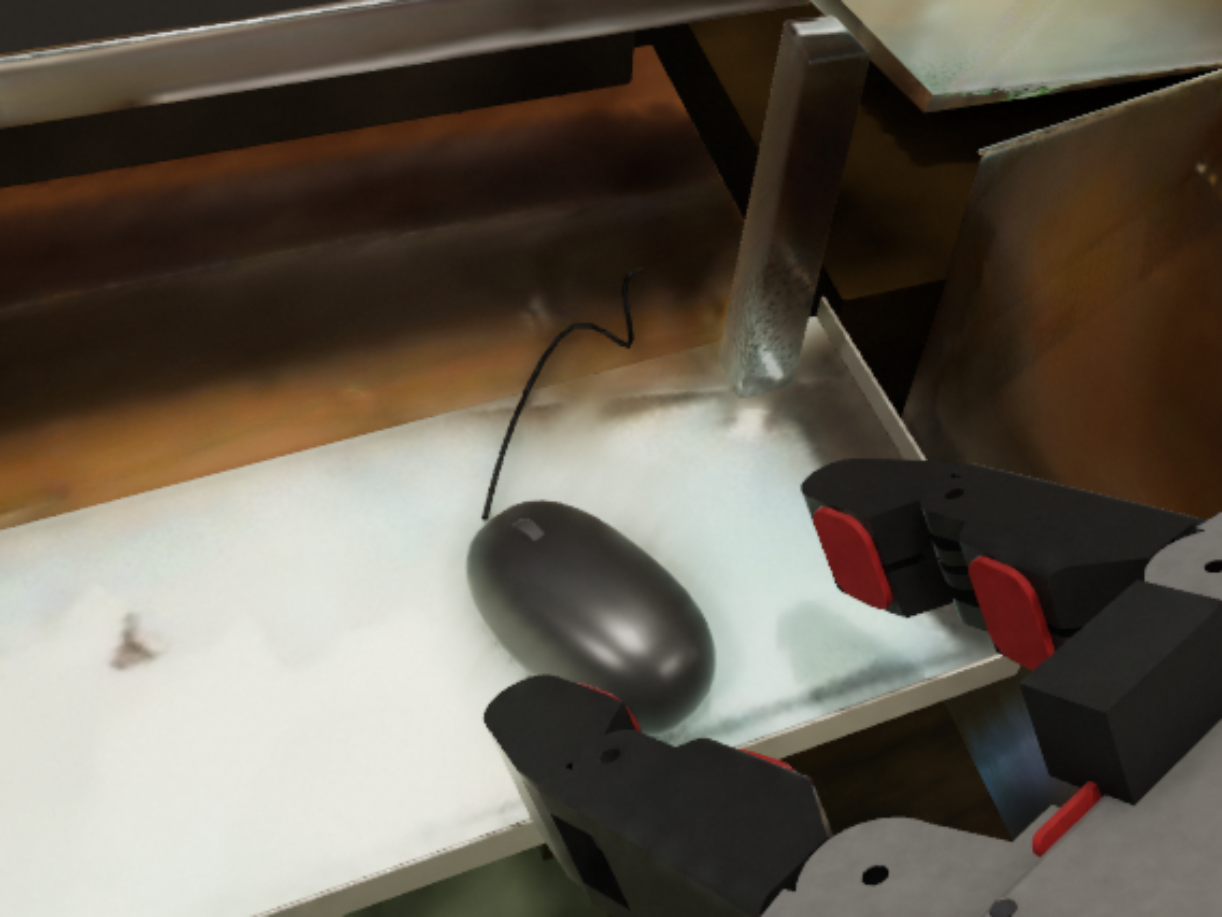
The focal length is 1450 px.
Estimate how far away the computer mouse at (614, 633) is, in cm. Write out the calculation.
Physical span ≈ 10.4 cm
Edge pixels: (477, 530), (705, 701)
Span in pixels = √((705 − 477)² + (701 − 530)²) = 285 px
Depth = focal length × physical span / span in pixels = 1450 × 10.4 / 285 = 52.9 cm
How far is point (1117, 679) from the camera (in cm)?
28.6
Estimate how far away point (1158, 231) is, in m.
0.525
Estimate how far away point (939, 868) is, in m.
0.293
